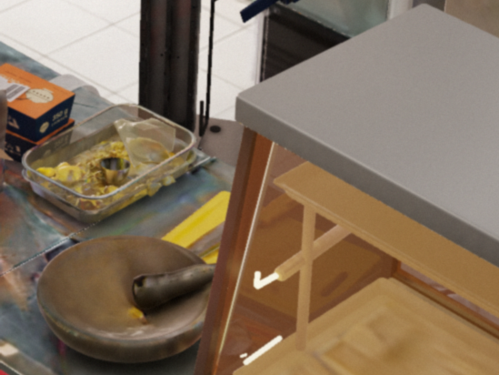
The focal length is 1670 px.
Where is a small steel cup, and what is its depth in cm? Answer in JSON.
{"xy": [115, 171], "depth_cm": 307.2}
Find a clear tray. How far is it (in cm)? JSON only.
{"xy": [60, 203], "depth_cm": 303.7}
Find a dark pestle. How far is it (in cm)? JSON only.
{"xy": [151, 290], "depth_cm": 276.0}
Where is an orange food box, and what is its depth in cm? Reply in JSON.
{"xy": [39, 107], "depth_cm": 309.6}
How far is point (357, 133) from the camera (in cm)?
220.4
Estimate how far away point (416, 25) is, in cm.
246.3
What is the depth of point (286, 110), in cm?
223.5
